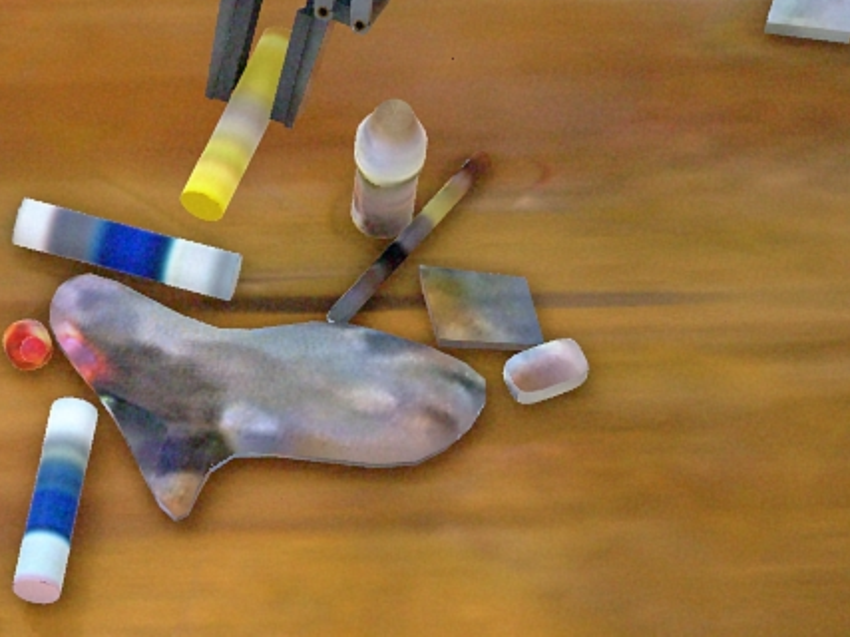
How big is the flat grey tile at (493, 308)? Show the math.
Physical size ≈ 5.3 cm
Endpoints: (426, 306), (535, 310)
Size in pixels = √((535 - 426)² + (310 - 306)²) = 109 px
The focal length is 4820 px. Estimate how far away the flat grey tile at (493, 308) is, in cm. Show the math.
Distance from the camera = focal length · physical size / size in pixels = 4820 · 5.3 / 109 = 234.4 cm
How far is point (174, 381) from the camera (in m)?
2.311
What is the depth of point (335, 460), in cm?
230.1
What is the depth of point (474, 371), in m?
2.331
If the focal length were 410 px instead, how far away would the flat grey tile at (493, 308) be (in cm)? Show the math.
Distance from the camera = focal length · physical size / size in pixels = 410 · 5.3 / 109 = 19.9 cm
